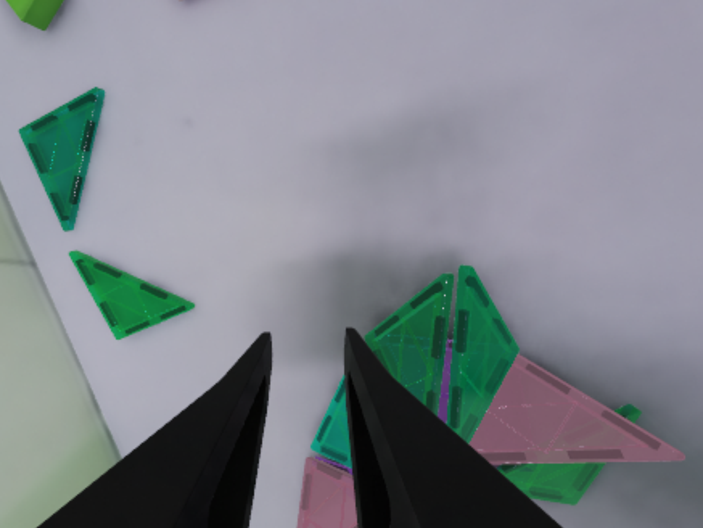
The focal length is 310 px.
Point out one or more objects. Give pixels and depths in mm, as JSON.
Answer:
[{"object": "pink triangle tile", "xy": [549, 427], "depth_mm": 158}, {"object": "green triangle tile", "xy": [473, 393], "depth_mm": 155}]

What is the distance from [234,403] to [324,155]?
13.8 cm

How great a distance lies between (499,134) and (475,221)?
44 mm

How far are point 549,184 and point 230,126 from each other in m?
0.173

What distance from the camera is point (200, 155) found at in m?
0.176

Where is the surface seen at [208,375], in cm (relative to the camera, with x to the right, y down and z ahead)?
(-10.6, 8.1, 21.3)

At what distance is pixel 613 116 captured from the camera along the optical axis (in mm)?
153

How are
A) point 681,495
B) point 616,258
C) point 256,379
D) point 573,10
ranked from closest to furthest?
point 256,379 → point 573,10 → point 616,258 → point 681,495

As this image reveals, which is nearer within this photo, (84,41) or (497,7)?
(497,7)

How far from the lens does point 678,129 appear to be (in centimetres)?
15.2

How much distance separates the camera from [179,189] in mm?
183

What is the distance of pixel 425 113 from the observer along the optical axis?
16.0cm

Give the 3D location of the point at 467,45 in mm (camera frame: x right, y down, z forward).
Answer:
(54, -104, 151)

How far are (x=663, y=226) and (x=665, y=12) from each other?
0.303ft

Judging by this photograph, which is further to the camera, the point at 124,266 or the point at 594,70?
the point at 124,266

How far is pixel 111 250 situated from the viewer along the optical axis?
198 millimetres

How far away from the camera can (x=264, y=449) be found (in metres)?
0.222

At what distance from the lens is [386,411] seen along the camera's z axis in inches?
2.52
